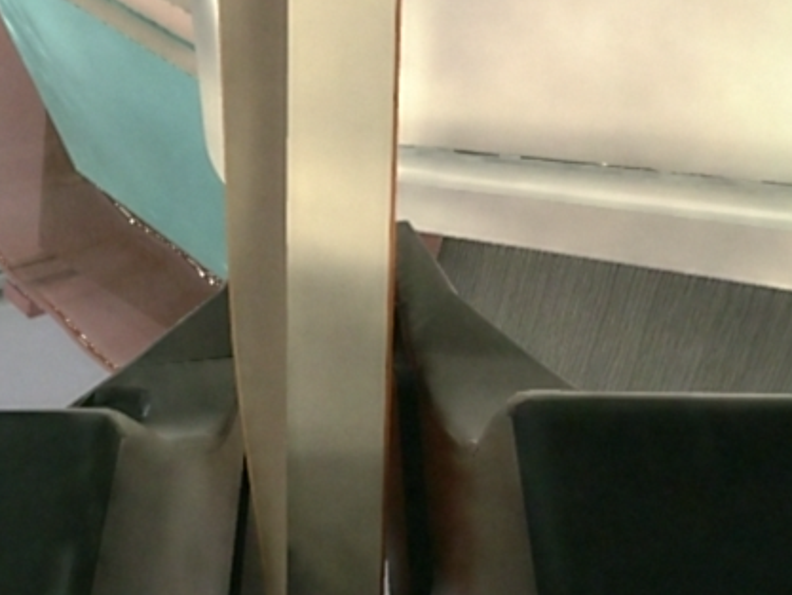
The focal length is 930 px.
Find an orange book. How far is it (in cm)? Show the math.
Position in the image: (325, 434)
Endpoints: (224, 175), (396, 175)
Size in pixels = 396 − 224 = 172 px
Real size ≈ 1.1 cm
Distance = focal length × real size / size in pixels = 930 × 1.1 / 172 = 5.9 cm
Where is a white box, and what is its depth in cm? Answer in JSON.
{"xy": [688, 240], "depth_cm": 23.7}
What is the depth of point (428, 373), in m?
0.09
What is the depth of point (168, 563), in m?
0.05
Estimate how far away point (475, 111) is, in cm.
30.5
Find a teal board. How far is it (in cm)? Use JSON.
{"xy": [164, 162], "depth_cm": 63.5}
